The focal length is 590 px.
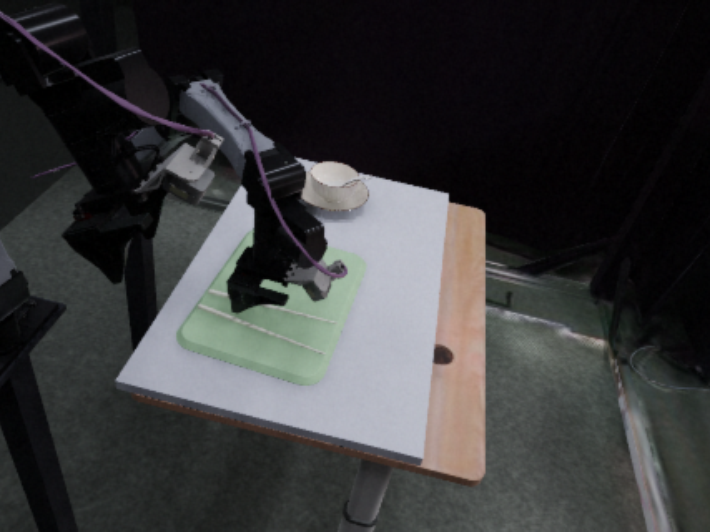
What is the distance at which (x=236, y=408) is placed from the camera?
0.92m

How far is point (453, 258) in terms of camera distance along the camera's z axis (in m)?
1.35

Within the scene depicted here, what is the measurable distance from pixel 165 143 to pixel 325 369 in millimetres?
495

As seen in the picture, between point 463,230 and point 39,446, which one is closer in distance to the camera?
point 39,446

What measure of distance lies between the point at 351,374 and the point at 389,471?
0.17 metres

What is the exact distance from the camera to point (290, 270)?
967 mm

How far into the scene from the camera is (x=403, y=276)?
1241 mm

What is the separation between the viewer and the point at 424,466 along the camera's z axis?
0.92 m

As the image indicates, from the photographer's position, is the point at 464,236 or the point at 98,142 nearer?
the point at 98,142

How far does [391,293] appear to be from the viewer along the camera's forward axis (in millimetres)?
1194

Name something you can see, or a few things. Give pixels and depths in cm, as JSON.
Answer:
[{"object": "white bowl", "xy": [323, 172], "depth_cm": 142.9}, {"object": "white board", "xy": [376, 389], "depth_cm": 99.6}]

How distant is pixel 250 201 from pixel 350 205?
1.792ft

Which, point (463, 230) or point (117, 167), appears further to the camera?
point (463, 230)

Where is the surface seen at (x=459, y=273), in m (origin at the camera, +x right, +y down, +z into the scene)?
(0.231, 0.017, 1.314)

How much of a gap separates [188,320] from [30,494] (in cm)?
54.2

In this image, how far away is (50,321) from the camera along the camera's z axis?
3.247ft

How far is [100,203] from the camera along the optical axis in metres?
0.63

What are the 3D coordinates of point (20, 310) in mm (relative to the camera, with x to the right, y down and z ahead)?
(-563, 74, 985)
